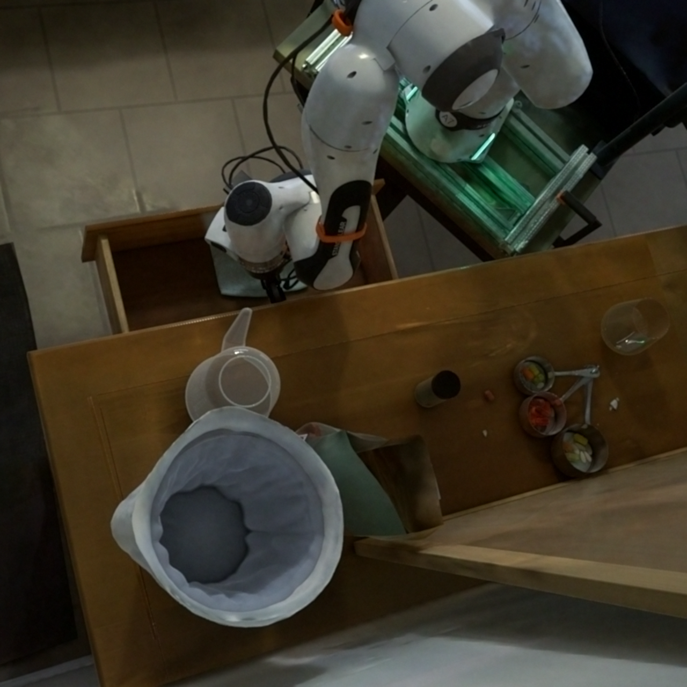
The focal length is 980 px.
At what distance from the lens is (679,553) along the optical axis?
0.888 meters

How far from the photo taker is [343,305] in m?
1.559

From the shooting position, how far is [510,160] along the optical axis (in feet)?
6.004

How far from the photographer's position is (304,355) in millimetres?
1521

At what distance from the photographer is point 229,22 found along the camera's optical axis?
8.519 ft

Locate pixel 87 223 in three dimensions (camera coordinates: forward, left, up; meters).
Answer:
(2.362, 0.617, 0.289)

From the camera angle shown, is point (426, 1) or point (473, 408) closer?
point (426, 1)

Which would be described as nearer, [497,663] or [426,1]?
[497,663]

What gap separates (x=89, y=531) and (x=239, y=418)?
370 millimetres

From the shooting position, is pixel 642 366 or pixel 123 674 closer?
pixel 123 674

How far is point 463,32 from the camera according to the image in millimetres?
1121

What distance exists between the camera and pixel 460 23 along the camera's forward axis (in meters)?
1.123

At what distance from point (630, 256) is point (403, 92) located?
0.498 meters

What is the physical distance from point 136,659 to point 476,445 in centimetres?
60.9

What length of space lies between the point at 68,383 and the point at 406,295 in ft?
1.800

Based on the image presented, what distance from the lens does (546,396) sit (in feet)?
5.295

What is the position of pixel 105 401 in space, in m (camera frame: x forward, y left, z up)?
(1.417, 0.344, -0.084)
